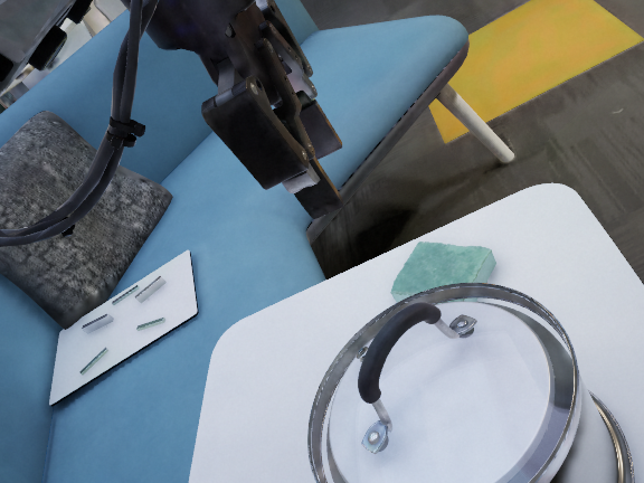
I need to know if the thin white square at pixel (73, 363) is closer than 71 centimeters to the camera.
nope
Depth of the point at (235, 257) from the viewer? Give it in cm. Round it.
115 centimeters
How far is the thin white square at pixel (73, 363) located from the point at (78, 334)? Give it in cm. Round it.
8 centimeters
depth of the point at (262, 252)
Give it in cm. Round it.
113 centimeters
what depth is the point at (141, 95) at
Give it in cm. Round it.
155 centimeters
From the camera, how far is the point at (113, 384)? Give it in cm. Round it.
106 centimeters
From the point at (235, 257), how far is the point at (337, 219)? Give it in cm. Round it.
81 centimeters
